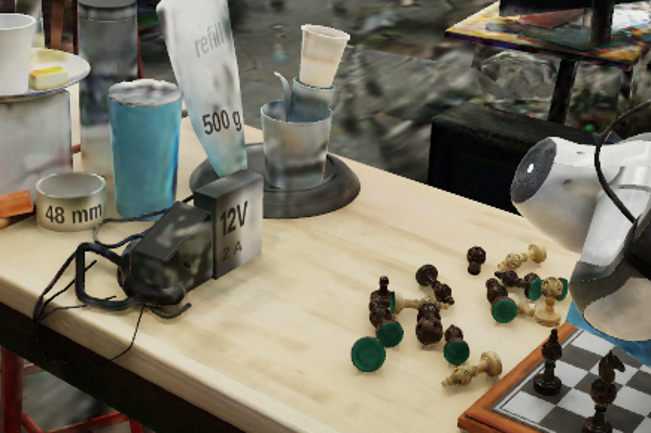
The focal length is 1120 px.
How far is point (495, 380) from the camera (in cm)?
119.8
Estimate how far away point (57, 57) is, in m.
1.621
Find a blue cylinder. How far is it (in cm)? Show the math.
Position in the image: (133, 133)
Edge pixels: (111, 150), (180, 145)
Size in the image = √((180 - 111)² + (150 - 145)²) = 69 px
Actual size ≈ 8.9 cm
Depth = focal length × actual size / size in the image = 1120 × 8.9 / 69 = 144.5 cm
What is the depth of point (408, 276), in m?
1.410
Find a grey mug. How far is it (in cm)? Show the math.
Position in the image: (304, 146)
Edge pixels: (263, 141), (327, 150)
Size in the image = √((327 - 263)² + (150 - 141)²) = 65 px
Actual size ≈ 9.0 cm
Depth = focal length × actual size / size in the image = 1120 × 9.0 / 65 = 155.1 cm
